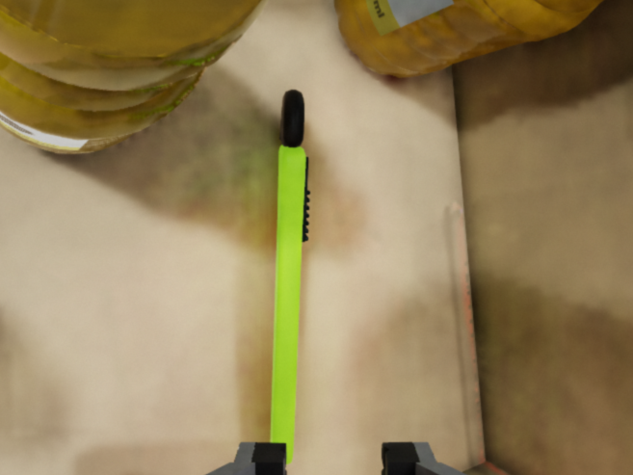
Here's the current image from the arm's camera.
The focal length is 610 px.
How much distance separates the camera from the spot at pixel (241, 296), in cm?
25 centimeters.
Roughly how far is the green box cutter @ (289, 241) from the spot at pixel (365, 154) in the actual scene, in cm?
7 centimeters.
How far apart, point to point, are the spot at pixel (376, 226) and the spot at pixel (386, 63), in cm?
7 centimeters.
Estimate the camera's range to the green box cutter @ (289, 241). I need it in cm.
23 centimeters.
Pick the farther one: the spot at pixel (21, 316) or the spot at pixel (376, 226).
The spot at pixel (376, 226).
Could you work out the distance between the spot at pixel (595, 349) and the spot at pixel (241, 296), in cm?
14 centimeters.
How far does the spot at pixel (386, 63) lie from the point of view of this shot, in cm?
25 centimeters.
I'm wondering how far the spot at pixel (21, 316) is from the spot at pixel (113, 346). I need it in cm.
3 centimeters.
